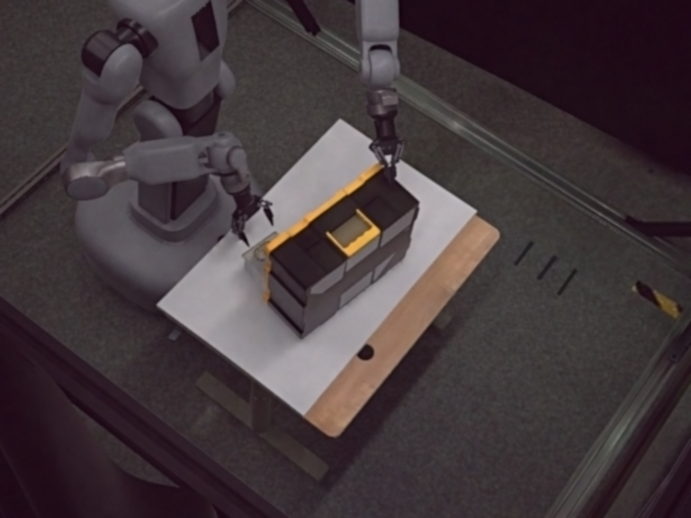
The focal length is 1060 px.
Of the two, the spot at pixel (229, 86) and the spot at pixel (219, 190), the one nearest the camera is the spot at pixel (229, 86).
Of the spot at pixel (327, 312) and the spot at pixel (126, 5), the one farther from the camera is the spot at pixel (327, 312).
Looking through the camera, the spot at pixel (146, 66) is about 256 centimeters away.
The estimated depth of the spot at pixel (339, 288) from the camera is 272 centimeters.
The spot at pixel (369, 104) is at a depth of 266 centimeters.
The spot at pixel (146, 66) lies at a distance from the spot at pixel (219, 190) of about 92 centimeters.
